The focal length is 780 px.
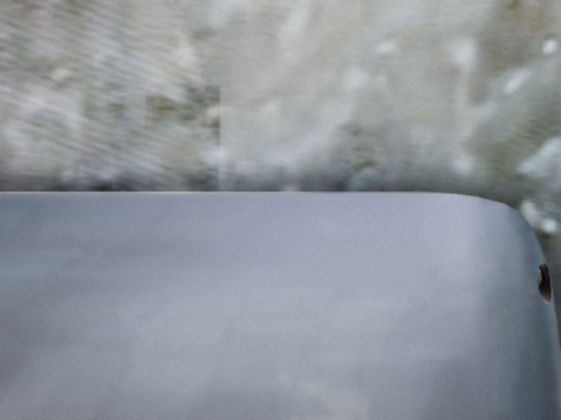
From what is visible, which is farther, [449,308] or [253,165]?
[253,165]

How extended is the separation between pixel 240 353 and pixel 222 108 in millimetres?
49

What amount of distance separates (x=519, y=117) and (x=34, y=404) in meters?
0.097

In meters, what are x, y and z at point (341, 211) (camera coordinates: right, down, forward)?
(0.010, 0.000, 0.125)

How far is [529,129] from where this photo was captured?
14.5cm

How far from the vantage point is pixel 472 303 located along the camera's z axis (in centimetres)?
11.7

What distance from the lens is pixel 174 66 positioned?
0.451 ft

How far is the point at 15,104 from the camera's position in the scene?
0.441ft

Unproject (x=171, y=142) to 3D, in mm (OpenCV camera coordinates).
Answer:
(-19, -12, 138)

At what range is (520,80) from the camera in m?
0.145

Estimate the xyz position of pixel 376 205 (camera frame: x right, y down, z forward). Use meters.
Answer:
(0.016, -0.001, 0.127)

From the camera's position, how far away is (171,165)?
0.138 meters

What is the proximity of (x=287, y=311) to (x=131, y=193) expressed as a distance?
0.107 feet

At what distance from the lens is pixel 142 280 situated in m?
0.112

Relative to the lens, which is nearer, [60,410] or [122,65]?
[60,410]

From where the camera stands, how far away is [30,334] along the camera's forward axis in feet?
0.346

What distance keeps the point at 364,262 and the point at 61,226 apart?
0.046m

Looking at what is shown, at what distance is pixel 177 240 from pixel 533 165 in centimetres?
7.0

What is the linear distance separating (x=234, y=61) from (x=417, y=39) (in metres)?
0.034

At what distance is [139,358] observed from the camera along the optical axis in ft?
0.348

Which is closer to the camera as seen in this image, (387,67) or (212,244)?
(212,244)
